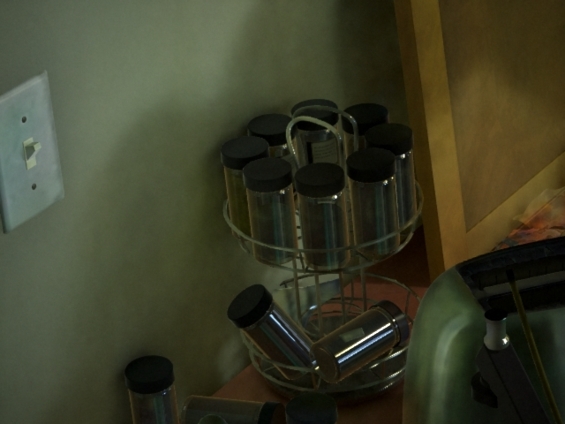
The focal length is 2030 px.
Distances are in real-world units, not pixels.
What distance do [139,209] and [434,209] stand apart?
35.8 cm

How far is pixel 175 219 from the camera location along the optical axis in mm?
1806

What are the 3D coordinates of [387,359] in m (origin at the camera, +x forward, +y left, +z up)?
(1.840, -0.095, -0.133)

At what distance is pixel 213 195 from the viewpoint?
184.5cm

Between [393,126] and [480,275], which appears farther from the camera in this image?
[393,126]

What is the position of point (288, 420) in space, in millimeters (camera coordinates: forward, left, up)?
(1710, -5, -176)

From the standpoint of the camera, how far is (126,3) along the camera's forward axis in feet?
5.51

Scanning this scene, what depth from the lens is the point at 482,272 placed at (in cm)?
171.3

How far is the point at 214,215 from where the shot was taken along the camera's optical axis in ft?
6.08

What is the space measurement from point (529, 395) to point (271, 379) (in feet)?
2.03

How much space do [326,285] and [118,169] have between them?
0.30 m

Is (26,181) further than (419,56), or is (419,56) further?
(419,56)

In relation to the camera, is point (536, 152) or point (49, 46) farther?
point (536, 152)

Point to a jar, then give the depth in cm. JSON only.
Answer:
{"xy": [149, 397], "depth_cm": 178.1}

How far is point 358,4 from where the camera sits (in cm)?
196.6

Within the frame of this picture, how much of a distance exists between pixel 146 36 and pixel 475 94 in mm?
431

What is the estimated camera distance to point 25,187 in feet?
5.33

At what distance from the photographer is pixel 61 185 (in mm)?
1659
